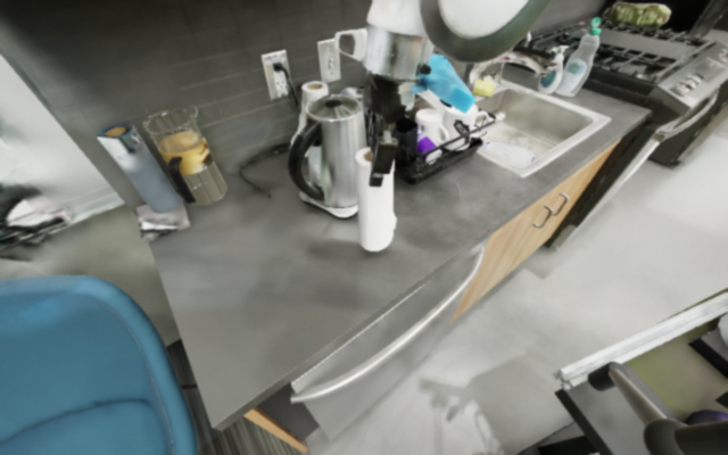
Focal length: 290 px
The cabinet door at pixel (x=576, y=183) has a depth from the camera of 115.7 centimeters.
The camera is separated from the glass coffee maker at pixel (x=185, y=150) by 63.5 centimeters.
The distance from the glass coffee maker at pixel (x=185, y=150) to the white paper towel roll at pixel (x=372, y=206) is 44.0 centimeters.
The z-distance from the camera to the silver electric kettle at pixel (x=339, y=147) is 59.8 centimeters.
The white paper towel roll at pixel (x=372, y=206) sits 52.3 centimeters from the camera.
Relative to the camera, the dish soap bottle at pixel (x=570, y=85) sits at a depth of 112.9 centimeters.
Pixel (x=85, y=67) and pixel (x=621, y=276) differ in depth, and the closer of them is pixel (x=85, y=67).
